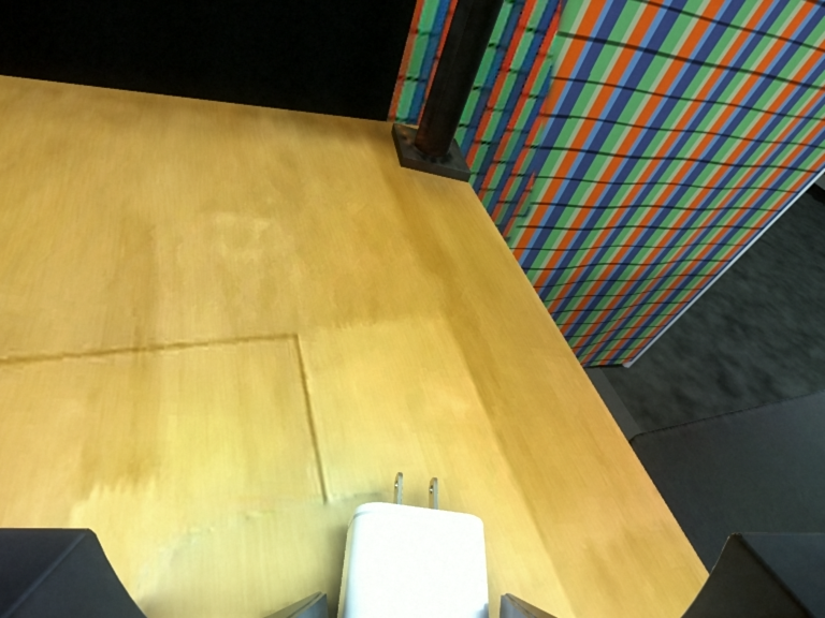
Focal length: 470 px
To center the spot at pixel x=85, y=423 on the tool axis, the gripper moves 11 cm to the left and 4 cm up.
Relative to where the gripper currently aims, the spot at pixel x=564, y=362 lies 8 cm to the right and 2 cm up.
The approach depth from the fingertips to the spot at pixel x=564, y=362 is about 12 cm.
The lateral offset of the spot at pixel x=504, y=415 from the gripper fingertips is 4 cm to the right.
The camera sees the spot at pixel x=85, y=423 at a depth of 16 cm.
In the camera picture, the jaws need to travel toward the spot at pixel x=504, y=415 by going up.
